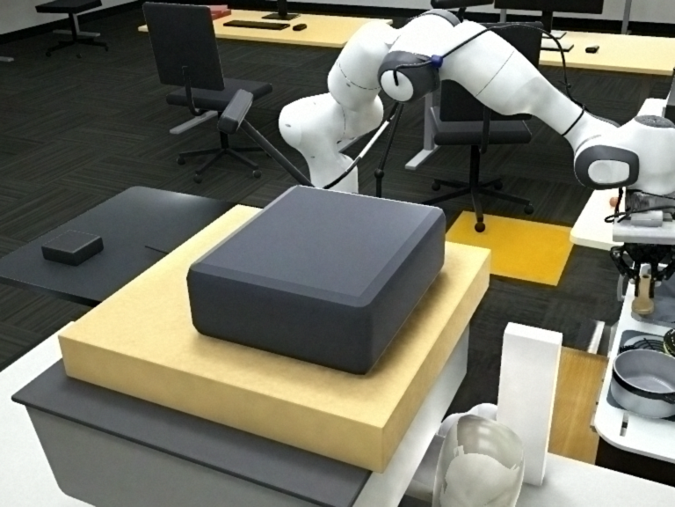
- which one closer to camera, the tall white box @ [541, 352] or the wooden utensil @ [648, 304]?
- Weighing the tall white box @ [541, 352] against the wooden utensil @ [648, 304] for camera distance, the nearer is the tall white box.
- Guess how far the point at [204, 221] is from the lens.
- The camera sees the point at [204, 221] at a depth of 2.26 metres.
- does the grey pot @ [640, 371] sit closer to the lens than the dark box @ [326, 281] does
- no
- Which one is more in the foreground, the point at [139, 205] or the point at [668, 127]?
- Depth-wise, of the point at [139, 205] and the point at [668, 127], the nearer is the point at [668, 127].
- Is the point at [596, 460] more distant from the camera than 0.9 metres?
- yes
